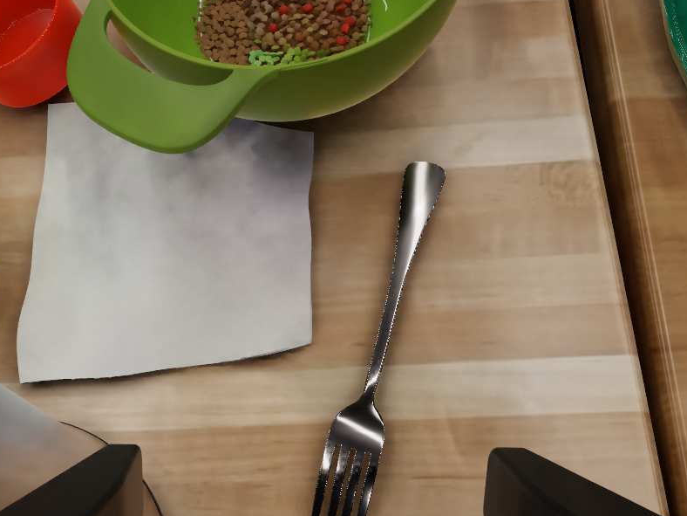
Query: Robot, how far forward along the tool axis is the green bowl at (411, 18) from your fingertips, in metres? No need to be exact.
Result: 0.29 metres.
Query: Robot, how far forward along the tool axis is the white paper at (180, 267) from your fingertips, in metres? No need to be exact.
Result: 0.32 metres.
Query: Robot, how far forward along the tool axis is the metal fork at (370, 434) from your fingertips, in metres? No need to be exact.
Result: 0.24 metres.
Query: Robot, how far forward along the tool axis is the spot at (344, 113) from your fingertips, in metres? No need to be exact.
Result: 0.38 metres.
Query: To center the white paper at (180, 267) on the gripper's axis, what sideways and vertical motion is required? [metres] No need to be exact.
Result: Left by 0.05 metres and down by 0.06 metres.
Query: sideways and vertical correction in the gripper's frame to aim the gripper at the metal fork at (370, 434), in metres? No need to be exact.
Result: Right by 0.04 metres and down by 0.11 metres.
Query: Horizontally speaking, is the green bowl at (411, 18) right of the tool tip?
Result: Yes.
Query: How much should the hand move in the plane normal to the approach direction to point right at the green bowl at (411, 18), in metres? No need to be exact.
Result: Right by 0.06 metres and up by 0.06 metres.
